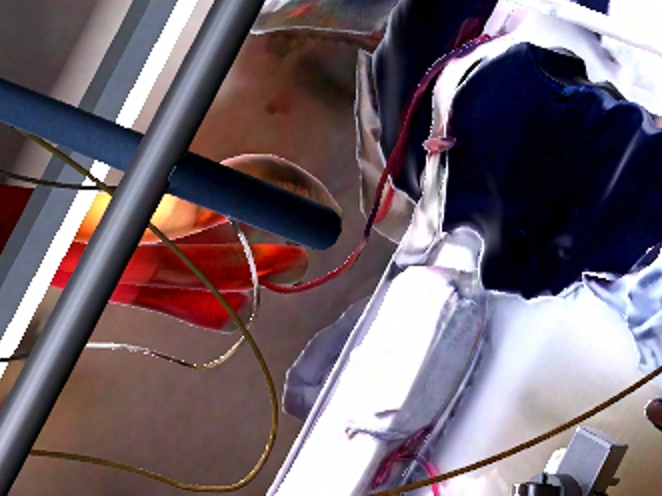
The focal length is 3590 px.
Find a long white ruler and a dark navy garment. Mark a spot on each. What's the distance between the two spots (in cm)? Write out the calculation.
Long white ruler: at (541, 3), depth ≈ 441.1 cm
Dark navy garment: at (515, 175), depth ≈ 434.1 cm
Difference in the image plane ≈ 21.3 cm
Depth difference = 441.1 − 434.1 = 7.0 cm
Distance = √(difference in the image plane² + depth difference²) = √(21.3² + 7.0²) = 22.4 cm
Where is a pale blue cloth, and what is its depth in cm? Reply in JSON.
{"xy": [659, 291], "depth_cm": 419.3}
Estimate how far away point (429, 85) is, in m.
4.485
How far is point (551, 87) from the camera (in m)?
4.339
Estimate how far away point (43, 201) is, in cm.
403.0
